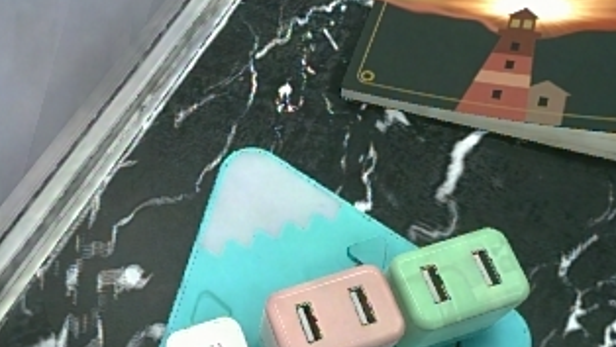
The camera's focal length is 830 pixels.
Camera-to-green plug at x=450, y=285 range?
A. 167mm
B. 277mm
B
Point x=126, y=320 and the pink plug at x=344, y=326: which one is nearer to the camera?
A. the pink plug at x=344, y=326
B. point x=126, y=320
A
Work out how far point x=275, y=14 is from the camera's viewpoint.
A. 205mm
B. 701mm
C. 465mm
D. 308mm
C
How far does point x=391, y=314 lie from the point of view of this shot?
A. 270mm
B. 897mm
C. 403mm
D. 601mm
A
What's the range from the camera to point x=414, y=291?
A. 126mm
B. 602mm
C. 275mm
C
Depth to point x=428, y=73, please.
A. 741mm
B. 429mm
B
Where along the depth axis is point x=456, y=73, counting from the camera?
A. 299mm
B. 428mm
B
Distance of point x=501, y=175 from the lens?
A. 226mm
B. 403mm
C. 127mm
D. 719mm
B
